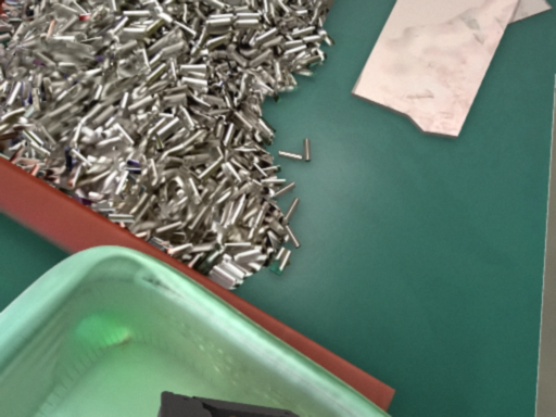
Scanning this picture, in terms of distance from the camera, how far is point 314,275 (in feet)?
1.124

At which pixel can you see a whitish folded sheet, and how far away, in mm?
[433, 88], 391 mm

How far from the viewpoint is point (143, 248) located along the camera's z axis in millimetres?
317

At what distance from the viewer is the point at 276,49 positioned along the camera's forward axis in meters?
0.398

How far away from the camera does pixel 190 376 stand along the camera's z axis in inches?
12.41

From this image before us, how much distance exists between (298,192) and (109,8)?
18.6 cm

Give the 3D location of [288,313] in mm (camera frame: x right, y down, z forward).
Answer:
(7, 67, 334)

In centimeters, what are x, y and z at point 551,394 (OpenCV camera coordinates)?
(52.7, 35.9, 100.7)

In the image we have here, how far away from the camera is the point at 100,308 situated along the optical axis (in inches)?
11.39

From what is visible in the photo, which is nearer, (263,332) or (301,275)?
(263,332)

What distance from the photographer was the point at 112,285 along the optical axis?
0.273m

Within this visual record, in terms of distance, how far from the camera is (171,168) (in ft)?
1.140

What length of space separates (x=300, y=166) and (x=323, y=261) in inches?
2.80

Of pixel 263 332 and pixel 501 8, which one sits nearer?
pixel 263 332

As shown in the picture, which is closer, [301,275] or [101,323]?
[101,323]

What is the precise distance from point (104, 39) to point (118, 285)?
186 mm

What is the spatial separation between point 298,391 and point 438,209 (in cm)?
17.3

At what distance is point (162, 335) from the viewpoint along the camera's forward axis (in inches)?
12.03
